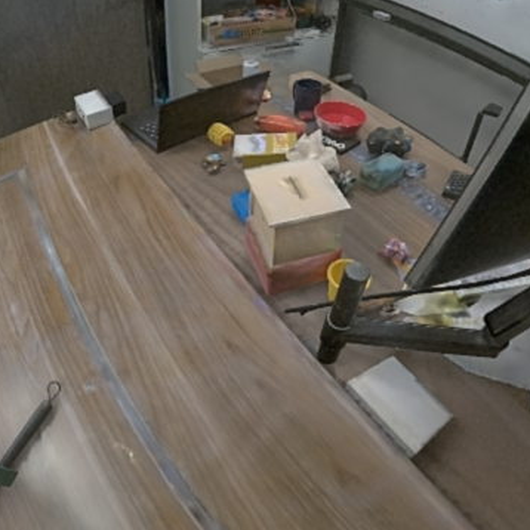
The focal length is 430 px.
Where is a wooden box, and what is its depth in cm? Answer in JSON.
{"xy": [289, 221], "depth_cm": 66.4}
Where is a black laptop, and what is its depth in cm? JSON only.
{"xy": [231, 95], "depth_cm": 109.0}
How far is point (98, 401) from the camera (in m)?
0.533
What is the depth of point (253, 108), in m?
1.215
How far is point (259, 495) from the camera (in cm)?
47.4
